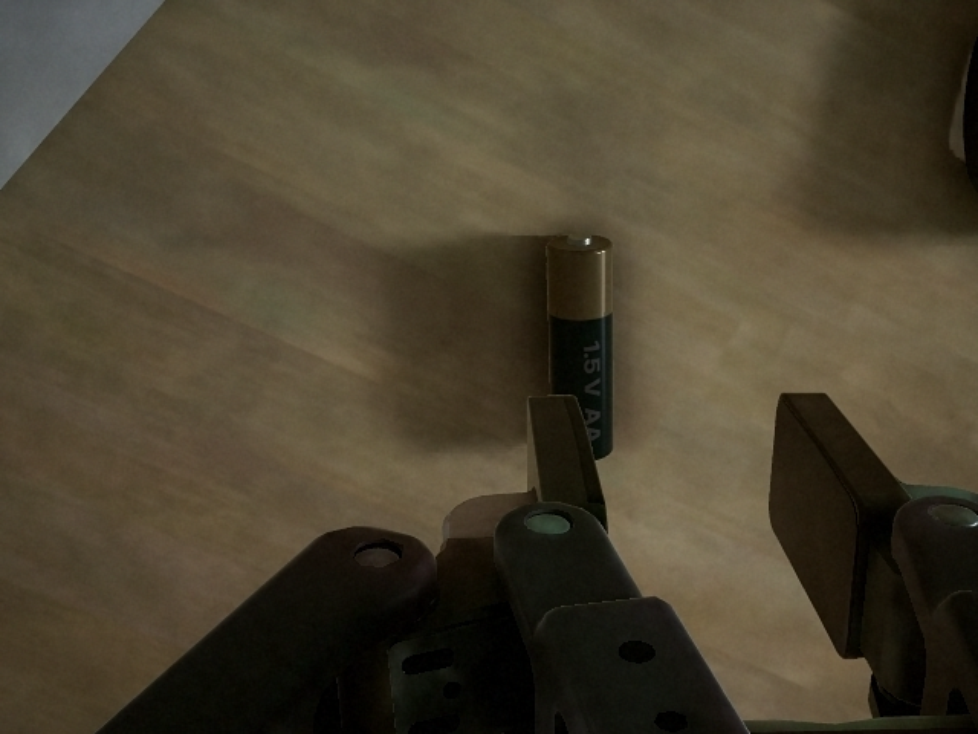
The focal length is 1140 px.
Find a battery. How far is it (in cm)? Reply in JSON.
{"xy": [578, 317], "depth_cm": 23.9}
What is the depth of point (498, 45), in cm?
23.3
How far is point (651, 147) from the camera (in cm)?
24.1
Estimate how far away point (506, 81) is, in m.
0.235
